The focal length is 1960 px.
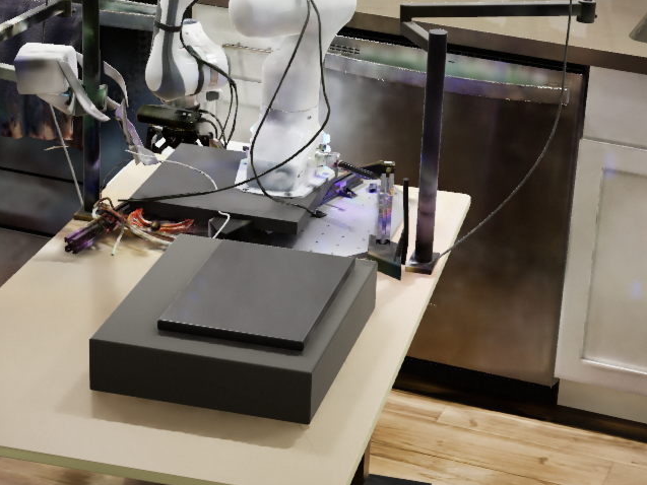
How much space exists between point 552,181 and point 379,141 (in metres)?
0.405

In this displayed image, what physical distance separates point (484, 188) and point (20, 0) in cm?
115.2

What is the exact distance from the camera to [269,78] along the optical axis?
3691mm

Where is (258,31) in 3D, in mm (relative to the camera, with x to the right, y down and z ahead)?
(-119, -387, 3609)

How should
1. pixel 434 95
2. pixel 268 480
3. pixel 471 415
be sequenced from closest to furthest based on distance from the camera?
pixel 268 480
pixel 434 95
pixel 471 415

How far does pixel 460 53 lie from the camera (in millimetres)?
4311

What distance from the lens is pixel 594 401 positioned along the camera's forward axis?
4.592 m

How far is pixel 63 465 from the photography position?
113.37 inches

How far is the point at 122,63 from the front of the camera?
4.564 m

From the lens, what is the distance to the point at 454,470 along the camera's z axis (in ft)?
14.201

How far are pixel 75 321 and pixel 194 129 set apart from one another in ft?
2.852

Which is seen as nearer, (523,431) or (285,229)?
(285,229)

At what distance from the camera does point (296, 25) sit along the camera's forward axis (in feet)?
11.926

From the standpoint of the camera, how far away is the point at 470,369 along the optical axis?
456.8 centimetres

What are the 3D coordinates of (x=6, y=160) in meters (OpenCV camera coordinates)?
(-0.771, -0.199, 4.776)

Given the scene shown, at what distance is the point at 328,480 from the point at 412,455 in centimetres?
155.8

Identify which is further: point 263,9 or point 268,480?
point 263,9
